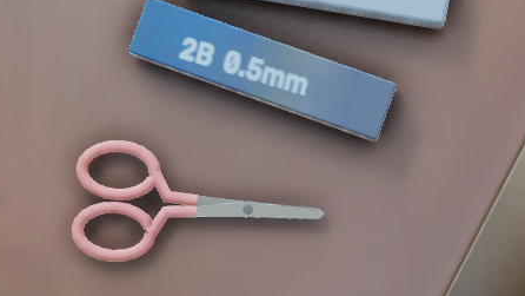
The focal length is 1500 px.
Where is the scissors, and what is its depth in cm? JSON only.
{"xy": [197, 202], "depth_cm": 58.6}
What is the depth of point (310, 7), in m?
0.589
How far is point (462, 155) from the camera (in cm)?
58.2
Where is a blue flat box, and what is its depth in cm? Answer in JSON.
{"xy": [165, 46], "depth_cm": 58.1}
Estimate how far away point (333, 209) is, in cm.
58.5
